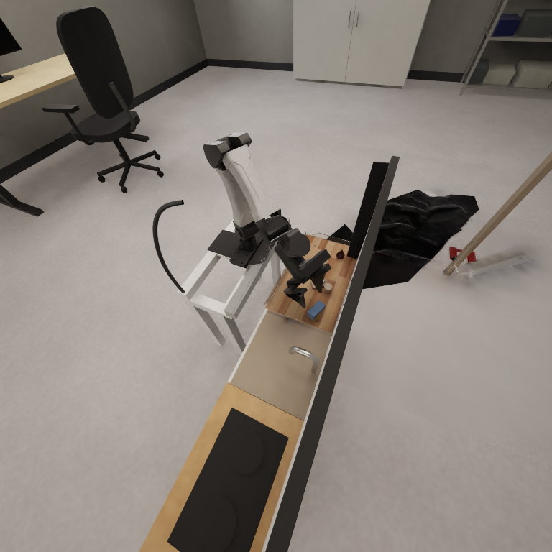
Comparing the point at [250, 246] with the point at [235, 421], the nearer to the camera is the point at [235, 421].
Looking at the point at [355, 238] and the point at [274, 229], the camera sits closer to the point at [274, 229].
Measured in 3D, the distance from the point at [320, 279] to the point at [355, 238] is 24.8 cm.
